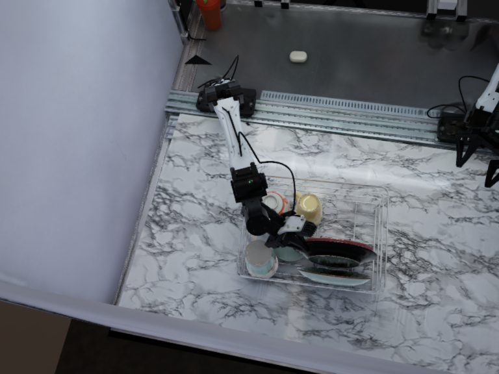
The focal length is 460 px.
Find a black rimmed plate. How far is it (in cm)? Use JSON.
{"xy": [334, 257], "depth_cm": 120.2}
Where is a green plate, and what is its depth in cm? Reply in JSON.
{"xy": [318, 276], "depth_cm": 118.0}
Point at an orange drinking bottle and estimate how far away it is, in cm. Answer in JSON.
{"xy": [204, 7], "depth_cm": 162.0}
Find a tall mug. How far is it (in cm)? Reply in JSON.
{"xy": [266, 263], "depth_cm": 122.4}
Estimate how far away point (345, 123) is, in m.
1.546
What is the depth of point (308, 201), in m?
1.312
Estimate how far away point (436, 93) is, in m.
1.557
